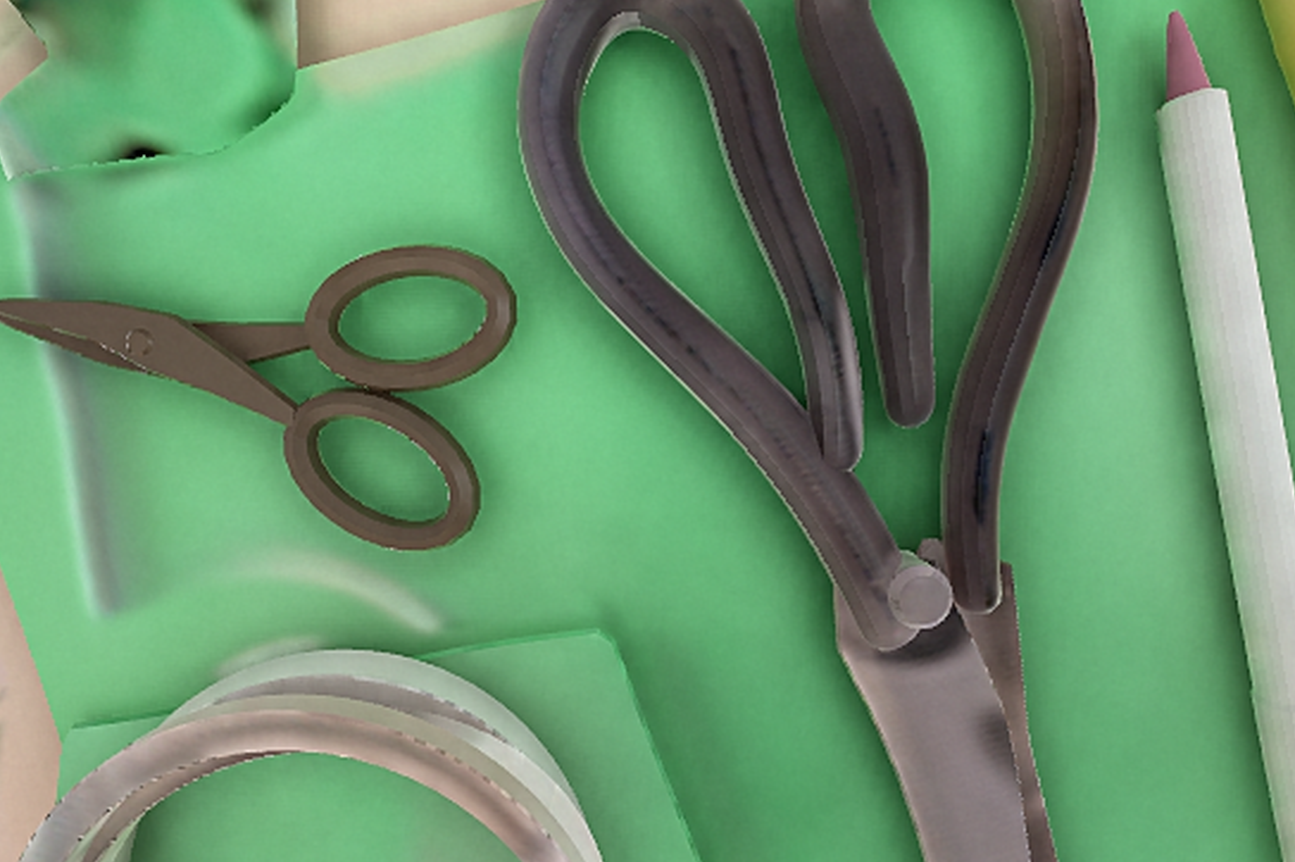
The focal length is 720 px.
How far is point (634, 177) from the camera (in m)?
0.12
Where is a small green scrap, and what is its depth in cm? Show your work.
Position in the image: (108, 94)
Edges: (35, 34), (297, 41)
Apparent size = sqrt((297 - 35)^2 + (41 - 34)^2) = 262 px
Real size ≈ 4.1 cm
Distance = focal length * real size / apparent size = 720 * 4.1 / 262 = 11.3 cm
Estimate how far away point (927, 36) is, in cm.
11.6
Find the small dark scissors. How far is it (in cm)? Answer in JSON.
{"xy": [167, 344], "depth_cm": 11.2}
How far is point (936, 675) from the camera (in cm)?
11.5
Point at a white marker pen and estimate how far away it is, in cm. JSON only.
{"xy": [1258, 432], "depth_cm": 11.1}
